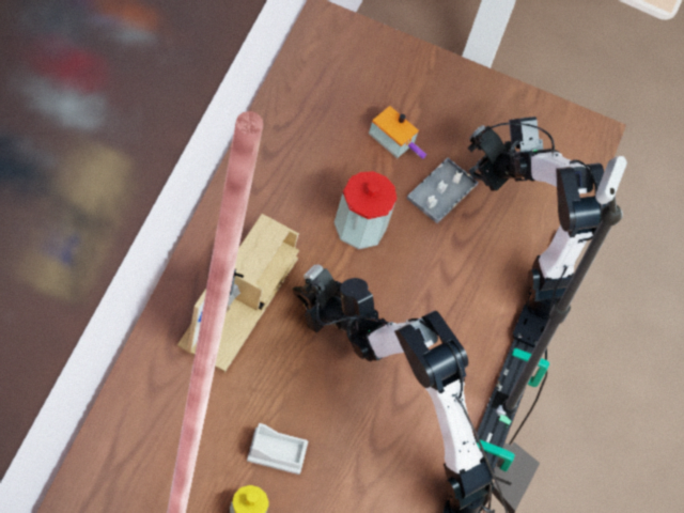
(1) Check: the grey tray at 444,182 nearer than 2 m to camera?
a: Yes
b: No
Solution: b
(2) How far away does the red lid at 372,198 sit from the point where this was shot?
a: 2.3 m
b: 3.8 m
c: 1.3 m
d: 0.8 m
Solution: b
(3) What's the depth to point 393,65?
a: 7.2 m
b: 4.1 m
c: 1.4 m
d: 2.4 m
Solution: b
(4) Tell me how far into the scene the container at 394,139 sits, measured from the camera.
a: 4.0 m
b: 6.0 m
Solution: a
